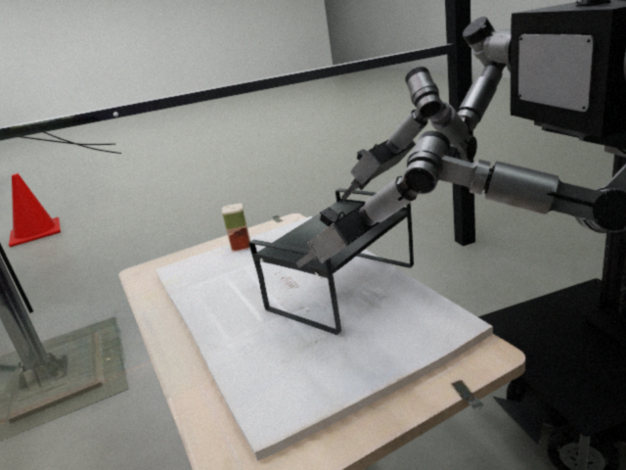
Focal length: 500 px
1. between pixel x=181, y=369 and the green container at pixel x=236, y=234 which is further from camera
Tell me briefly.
The green container at pixel x=236, y=234, by depth.
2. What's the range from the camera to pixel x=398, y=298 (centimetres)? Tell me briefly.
I'd say 112.3 centimetres.
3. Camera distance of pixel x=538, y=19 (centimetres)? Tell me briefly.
Depth: 103.0 centimetres.
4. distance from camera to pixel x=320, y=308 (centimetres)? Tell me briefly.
The camera is 113.5 centimetres from pixel x=320, y=308.
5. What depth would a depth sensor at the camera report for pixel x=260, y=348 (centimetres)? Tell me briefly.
I'd say 103.8 centimetres.
